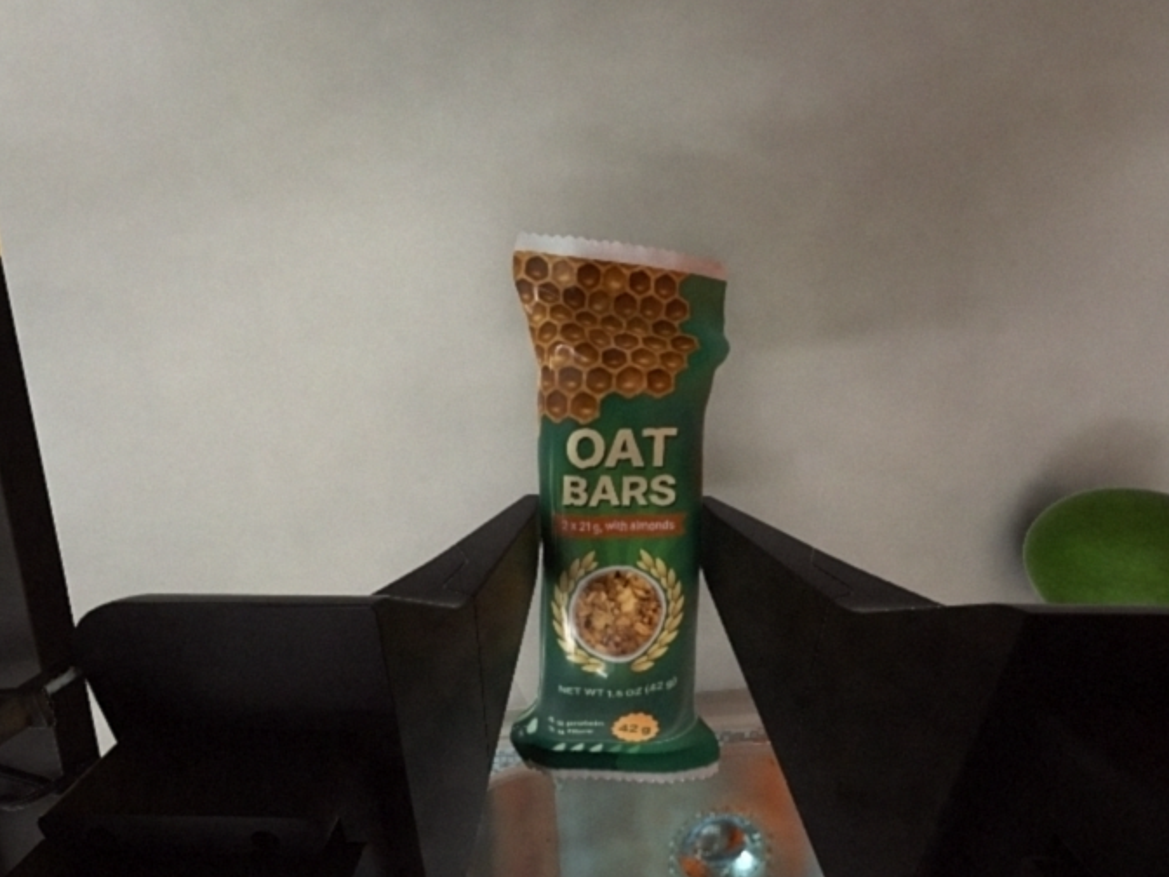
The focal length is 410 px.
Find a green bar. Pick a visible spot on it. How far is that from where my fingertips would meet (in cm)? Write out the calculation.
Where the fingertips would meet: at (612, 516), depth ≈ 11.0 cm
Green bar: at (618, 455), depth ≈ 9.2 cm
Forward = object depth - fingertip depth = 9.2 - 11.0 = -1.8 cm
Right of the fingertips ≈ 0.0 cm
Down from the fingertips ≈ -1.7 cm
Straight-line distance = sqrt(forward^2 + right^2 + down^2) = sqrt((-1.8)^2 + 0.0^2 + (-1.7)^2) = 2.5 cm
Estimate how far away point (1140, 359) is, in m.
0.182
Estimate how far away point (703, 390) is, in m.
0.093
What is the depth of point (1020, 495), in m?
0.186
